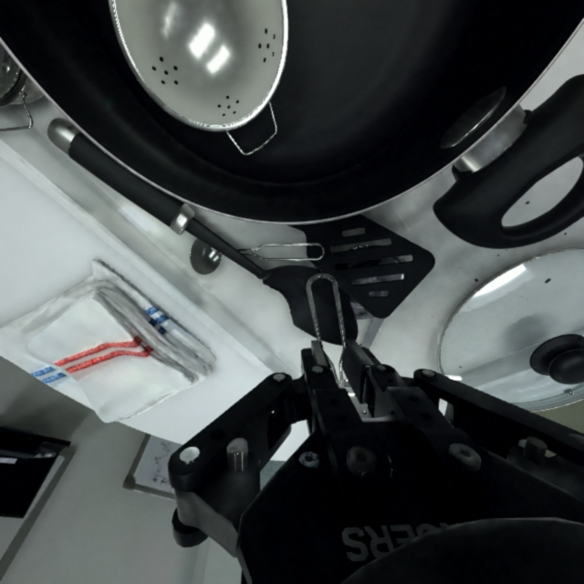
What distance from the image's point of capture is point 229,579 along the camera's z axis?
73.3 cm

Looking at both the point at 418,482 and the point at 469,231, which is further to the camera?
the point at 469,231

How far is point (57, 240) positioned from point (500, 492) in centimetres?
36.3

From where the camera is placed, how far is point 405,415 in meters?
0.084

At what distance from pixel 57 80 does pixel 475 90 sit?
8.16 inches

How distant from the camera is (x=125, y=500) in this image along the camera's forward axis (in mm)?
899

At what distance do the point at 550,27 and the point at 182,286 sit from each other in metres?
0.295

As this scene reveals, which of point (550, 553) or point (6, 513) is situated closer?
point (550, 553)

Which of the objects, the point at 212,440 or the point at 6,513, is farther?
the point at 6,513

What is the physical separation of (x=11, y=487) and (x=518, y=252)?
1.245 meters

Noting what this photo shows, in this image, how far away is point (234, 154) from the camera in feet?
0.689

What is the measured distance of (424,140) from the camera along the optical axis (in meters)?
0.160

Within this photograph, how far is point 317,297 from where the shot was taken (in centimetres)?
29.9

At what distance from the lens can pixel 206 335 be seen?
13.42 inches

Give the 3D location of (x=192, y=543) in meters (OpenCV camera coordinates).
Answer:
(-0.027, 0.069, 0.072)

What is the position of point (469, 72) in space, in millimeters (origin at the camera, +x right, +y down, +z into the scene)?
(103, -127, 152)

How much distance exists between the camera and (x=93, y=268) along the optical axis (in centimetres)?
27.5
